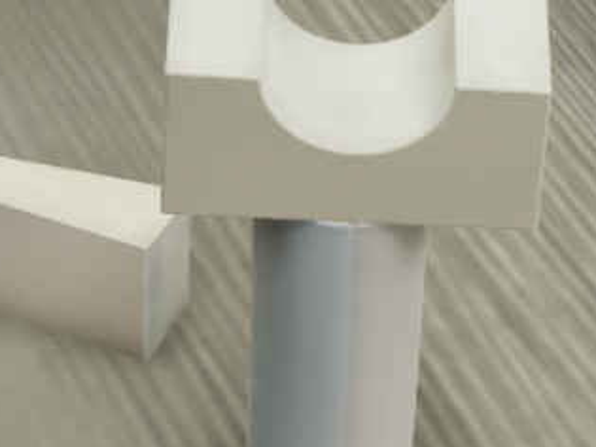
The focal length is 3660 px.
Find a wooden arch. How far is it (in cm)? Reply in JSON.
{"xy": [345, 127], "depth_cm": 59.4}
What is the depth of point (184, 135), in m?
0.59
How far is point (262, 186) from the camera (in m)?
0.59
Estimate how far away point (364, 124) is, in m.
0.59
